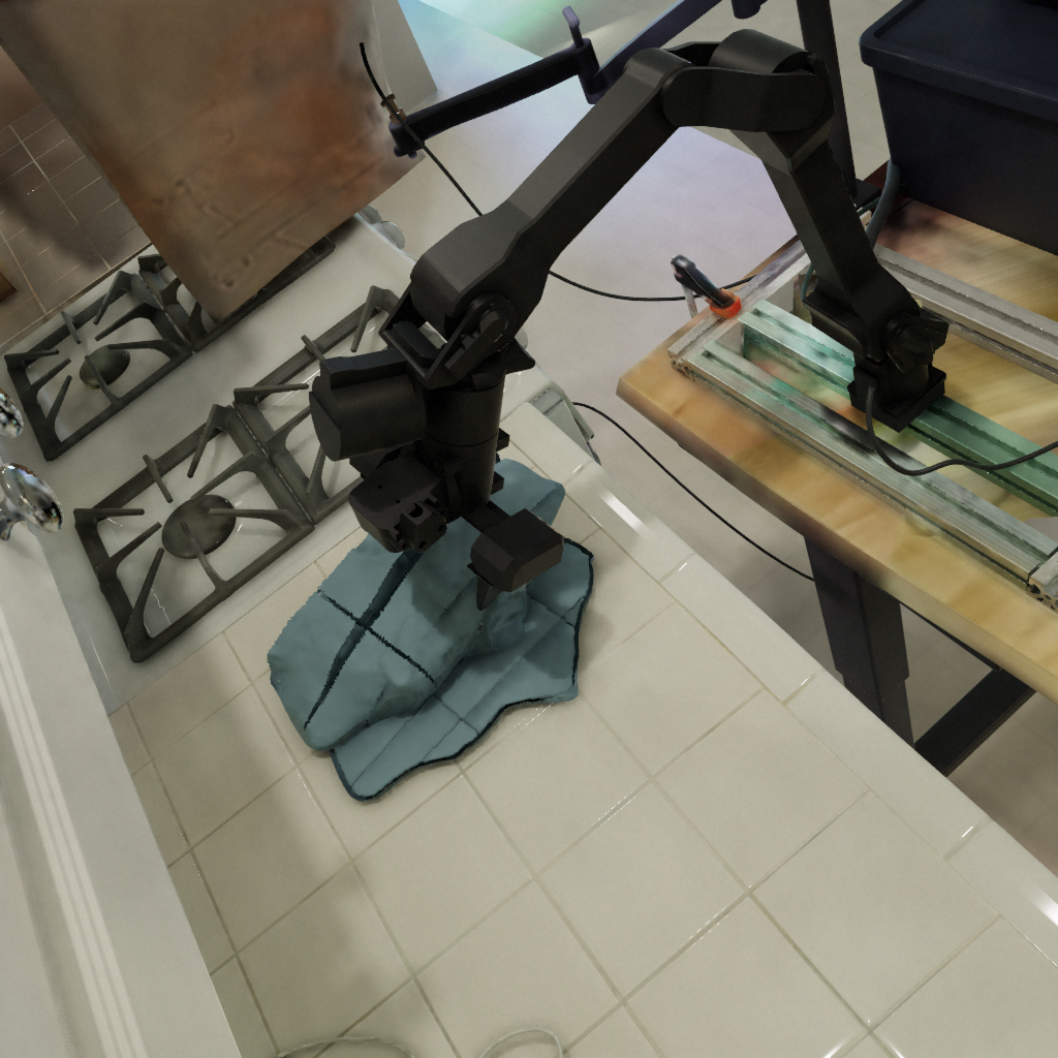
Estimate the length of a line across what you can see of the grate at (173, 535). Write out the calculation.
Actual size ≈ 22.9 cm
Edges: (100, 591), (271, 462)
Apparent size = √((271 − 100)² + (591 − 462)²) = 214 px
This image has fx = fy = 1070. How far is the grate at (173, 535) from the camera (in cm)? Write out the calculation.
Distance = focal length × actual size / apparent size = 1070 × 22.9 / 214 = 114.5 cm
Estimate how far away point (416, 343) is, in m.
0.701
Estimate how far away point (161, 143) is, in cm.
119.8
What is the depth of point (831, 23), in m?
1.087
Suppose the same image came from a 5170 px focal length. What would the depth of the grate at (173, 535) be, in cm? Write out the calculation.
Distance = focal length × actual size / apparent size = 5170 × 22.9 / 214 = 553.2 cm
